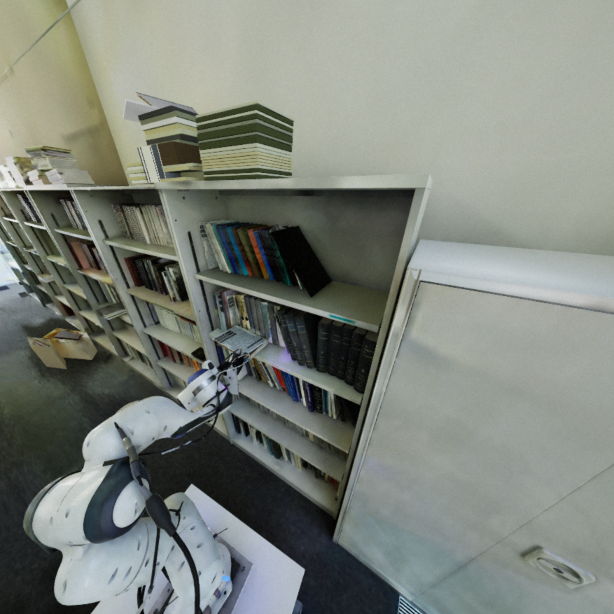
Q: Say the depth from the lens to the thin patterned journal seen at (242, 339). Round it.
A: About 112cm
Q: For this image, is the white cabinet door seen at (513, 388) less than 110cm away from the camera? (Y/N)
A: Y
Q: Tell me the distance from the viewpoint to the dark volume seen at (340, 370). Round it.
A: About 95cm
